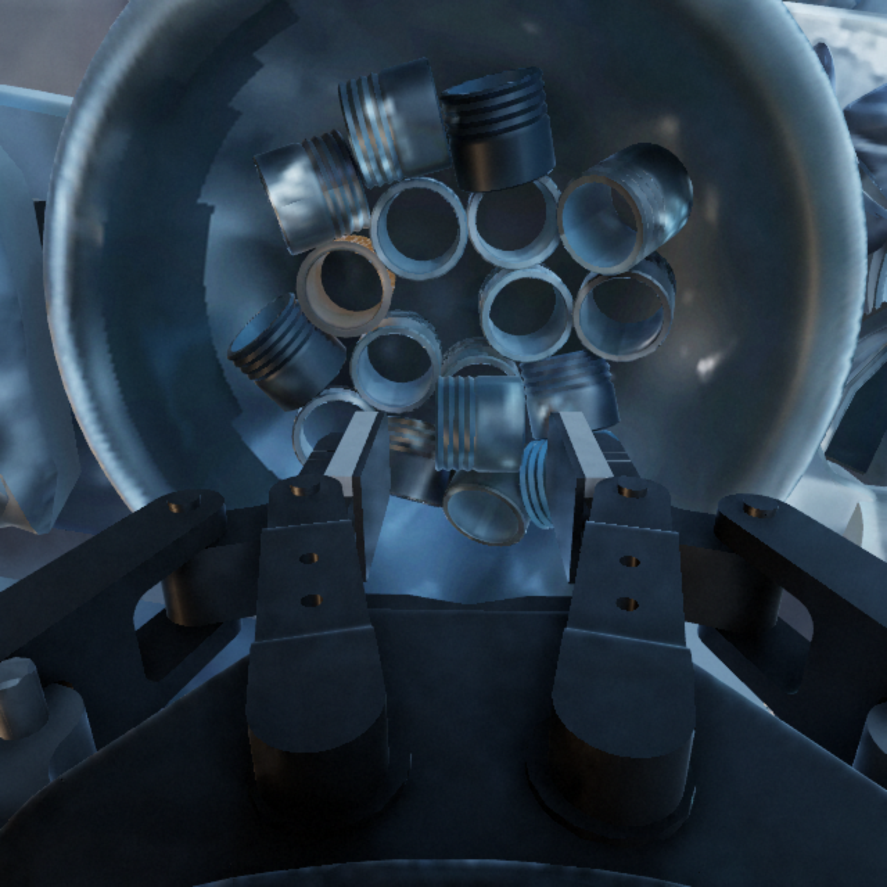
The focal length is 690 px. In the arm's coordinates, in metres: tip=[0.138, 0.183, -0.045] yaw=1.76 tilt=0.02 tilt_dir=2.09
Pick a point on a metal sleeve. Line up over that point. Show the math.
Metal sleeve: at (494, 409)
Where the gripper would land: (465, 400)
Error right in the picture ≈ 0.008 m
Error up in the picture ≈ -0.002 m
Picture right, in the arm's axes = (cos(yaw), sin(yaw)) = (cos(1.76), sin(1.76)) = (-0.188, 0.982)
Picture up, in the arm's axes = (-sin(yaw), cos(yaw)) = (-0.982, -0.188)
Move = error right × picture right + error up × picture up = 0.008 × (-0.188, 0.982) + (-0.002) × (-0.982, -0.188) = (0.000, 0.008) m
Goal = tip + move = (0.138, 0.183) + (0.000, 0.008) = (0.138, 0.191) m
Length of the move = √(0.000² + 0.008²) = 0.008 m
Lined up before moving (within 0.02 m)? 0.008 < 0.02, so yes
